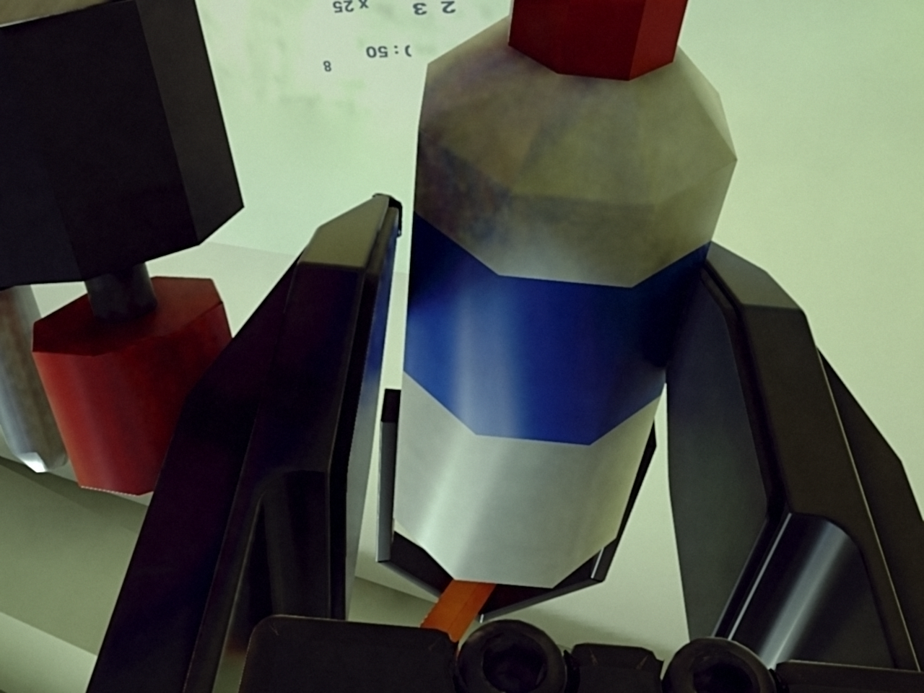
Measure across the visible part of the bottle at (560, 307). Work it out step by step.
Physical span ≈ 3.0 cm
Edges: (408, 288), (678, 323)
Span in pixels = √((678 − 408)² + (323 − 288)²) = 272 px
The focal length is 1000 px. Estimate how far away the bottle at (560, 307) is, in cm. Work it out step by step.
Distance = focal length × physical span / span in pixels = 1000 × 3.0 / 272 = 11.0 cm
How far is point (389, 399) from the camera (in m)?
0.14
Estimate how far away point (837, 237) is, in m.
1.50
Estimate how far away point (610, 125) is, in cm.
9.2
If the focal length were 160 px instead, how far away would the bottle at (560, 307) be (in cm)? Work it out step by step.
Distance = focal length × physical span / span in pixels = 160 × 3.0 / 272 = 1.8 cm
